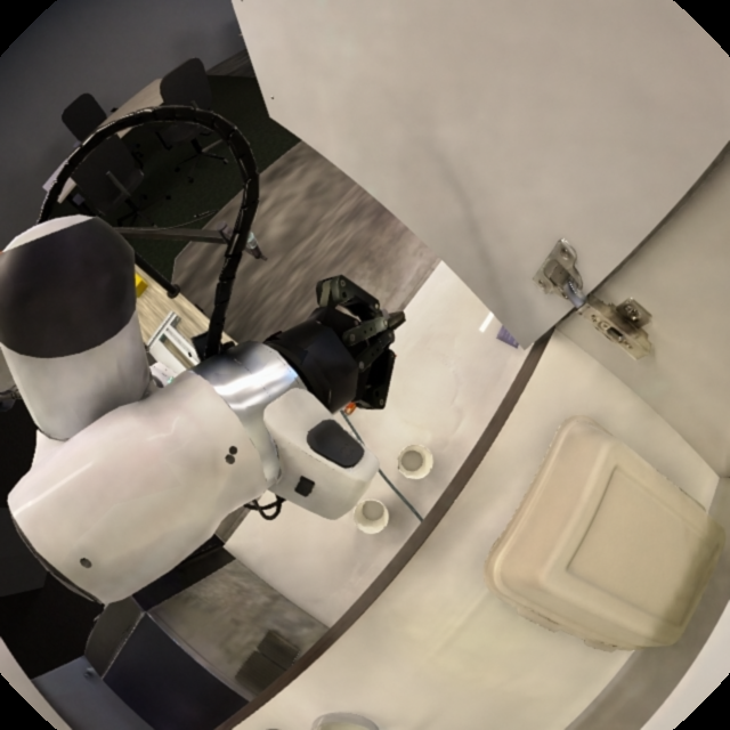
Kindly provide the distance between the spot at (581, 580) and the beige takeout container at pixel (582, 505). In millimeters, please.
Approximately 51 millimeters.

Depth comparison between the beige takeout container at pixel (582, 505) and the spot at (351, 91): which is farther?
The spot at (351, 91).

Which of the two, the spot at (148, 624) or the spot at (208, 528), is further from the camera?
The spot at (148, 624).

What's the distance to the spot at (581, 580) from the camera position, in millimeters?
Approximately 147 millimeters.

